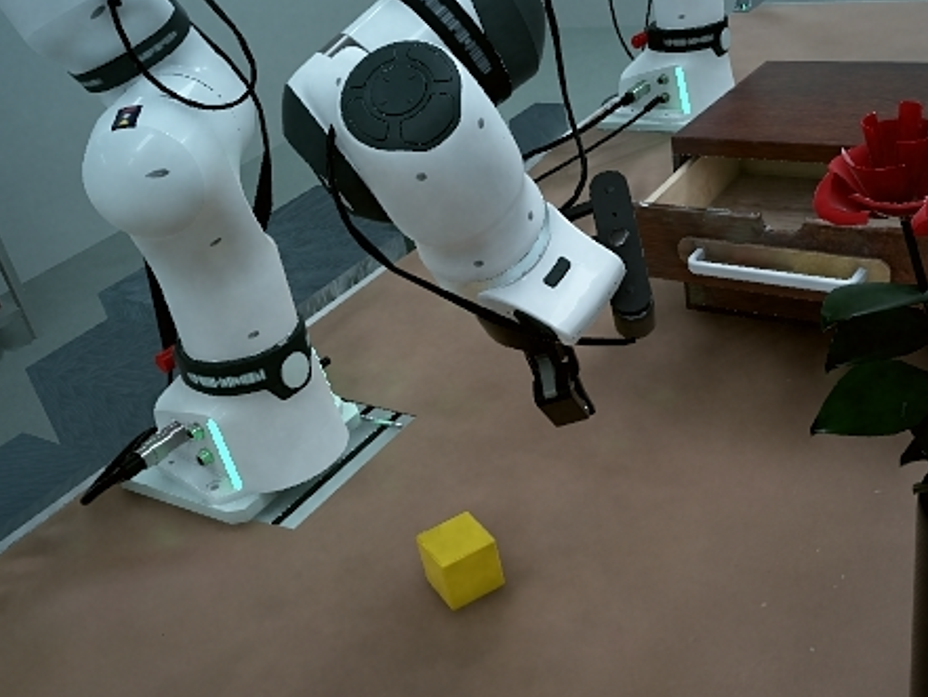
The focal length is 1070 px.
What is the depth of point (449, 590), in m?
0.861
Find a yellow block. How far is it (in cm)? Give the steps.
Location: (470, 561)
Edges: (442, 522), (479, 597)
Size in the image = √((479 − 442)² + (597 − 522)²) = 84 px
Physical size ≈ 6.9 cm
Distance = focal length × physical size / size in the image = 1070 × 6.9 / 84 = 87.9 cm
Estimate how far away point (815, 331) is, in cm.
115.1
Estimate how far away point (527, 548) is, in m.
0.927
